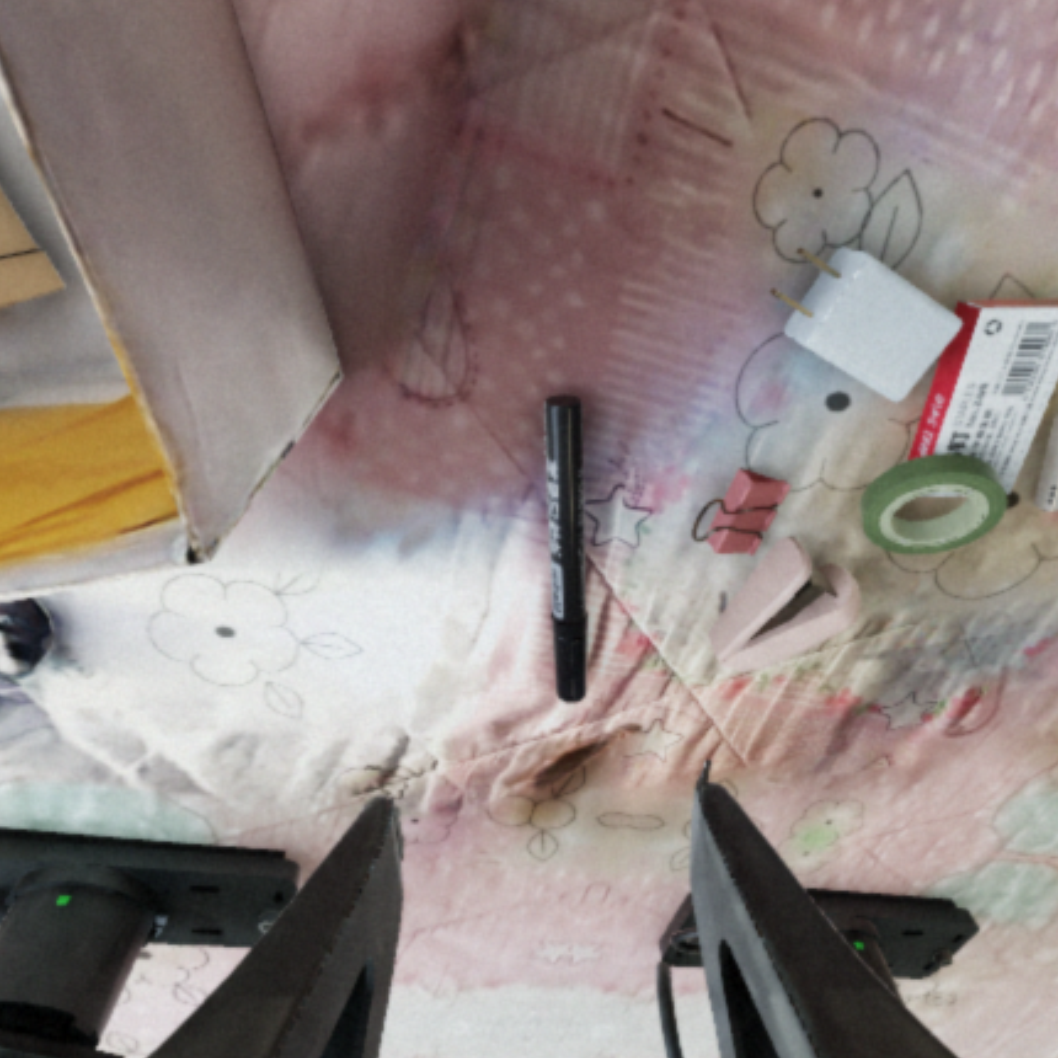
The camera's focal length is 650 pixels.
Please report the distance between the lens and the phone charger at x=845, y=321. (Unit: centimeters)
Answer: That's 20.2 cm.
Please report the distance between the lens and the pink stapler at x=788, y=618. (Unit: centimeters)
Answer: That's 26.4 cm.
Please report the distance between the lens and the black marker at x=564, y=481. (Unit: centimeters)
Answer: That's 23.1 cm.
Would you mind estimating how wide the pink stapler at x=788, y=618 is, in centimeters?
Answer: About 3.8 cm across.
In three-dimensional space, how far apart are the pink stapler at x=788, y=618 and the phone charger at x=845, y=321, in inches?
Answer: Looks like 4.6 in.
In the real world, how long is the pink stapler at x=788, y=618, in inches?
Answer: It measures roughly 2.2 in.
